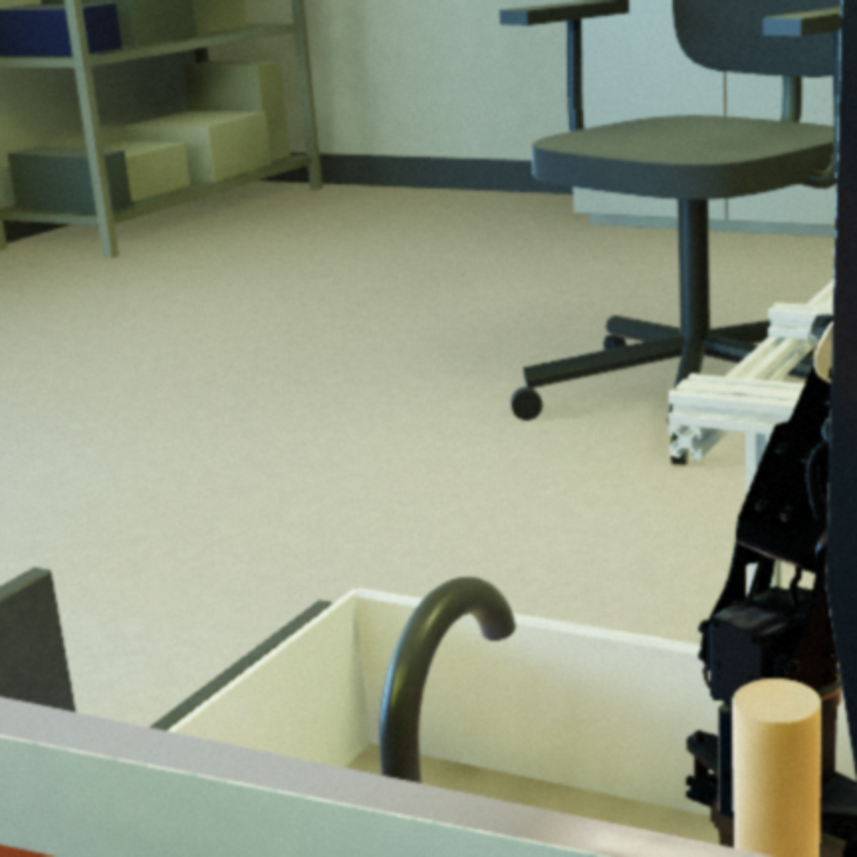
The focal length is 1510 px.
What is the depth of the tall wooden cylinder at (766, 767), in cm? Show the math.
Real size ≈ 2.9 cm
Opposite edges: (734, 767), (820, 767)
Apparent size = 820 - 734 = 86 px
Depth = focal length × real size / apparent size = 1510 × 2.9 / 86 = 50.9 cm
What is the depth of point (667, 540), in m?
2.177
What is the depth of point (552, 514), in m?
2.285
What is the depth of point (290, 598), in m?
2.049
